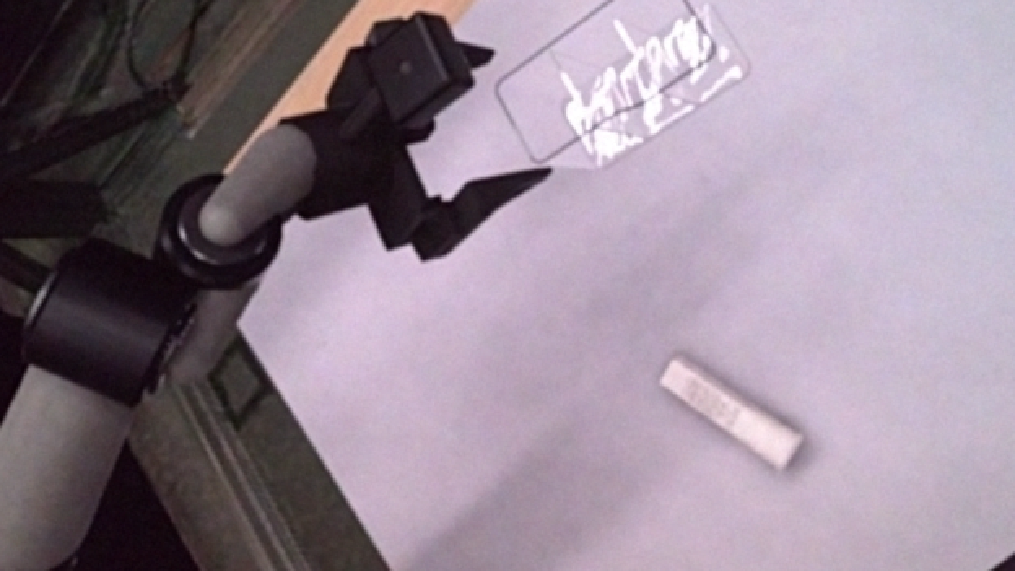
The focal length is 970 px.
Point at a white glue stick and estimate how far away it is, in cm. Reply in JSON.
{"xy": [708, 401], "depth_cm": 60.9}
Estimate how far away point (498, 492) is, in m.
0.701
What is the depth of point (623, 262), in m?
0.666
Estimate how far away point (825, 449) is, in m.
0.591
